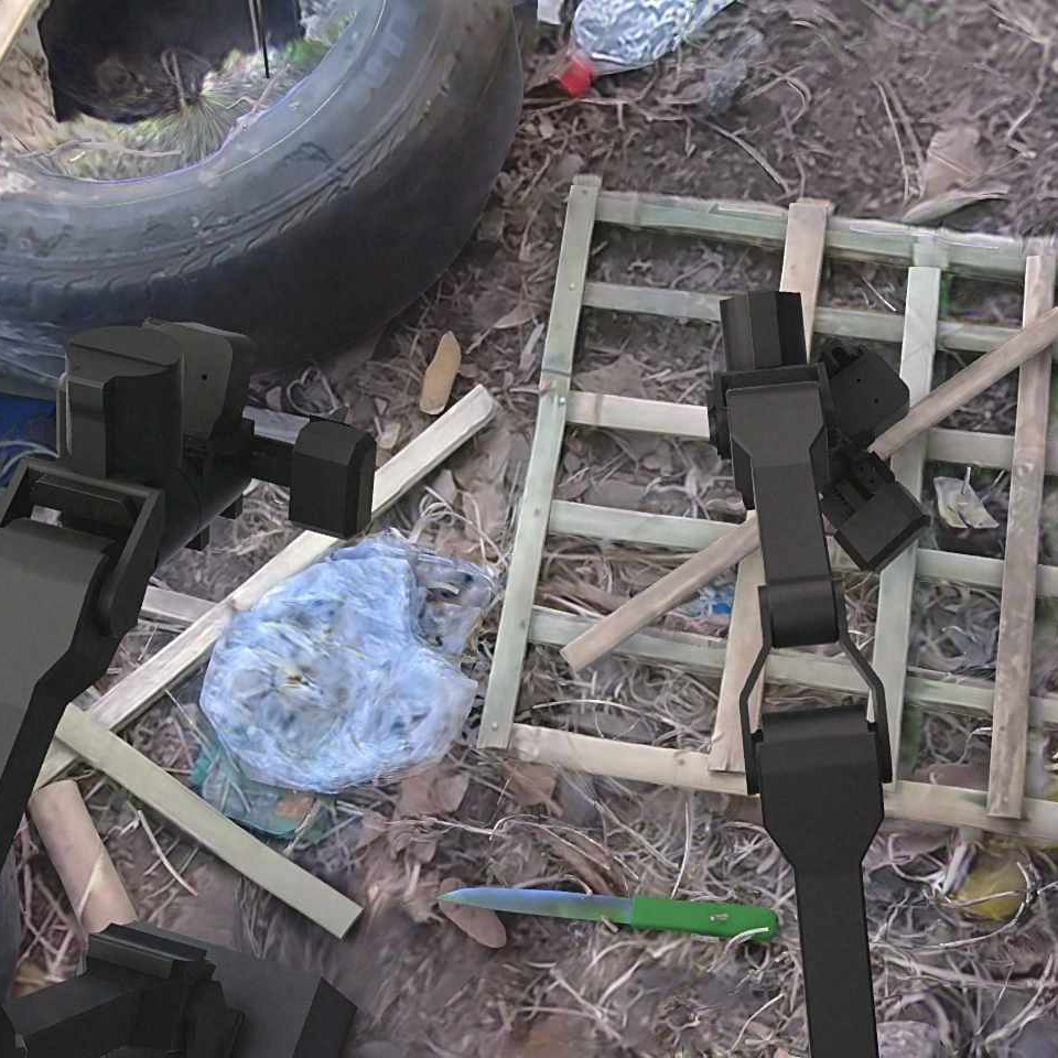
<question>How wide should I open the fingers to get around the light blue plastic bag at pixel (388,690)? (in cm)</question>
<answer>21 centimeters</answer>
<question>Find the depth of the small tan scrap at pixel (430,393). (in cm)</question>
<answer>159 centimeters</answer>
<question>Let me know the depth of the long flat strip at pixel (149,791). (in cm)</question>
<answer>148 centimeters</answer>
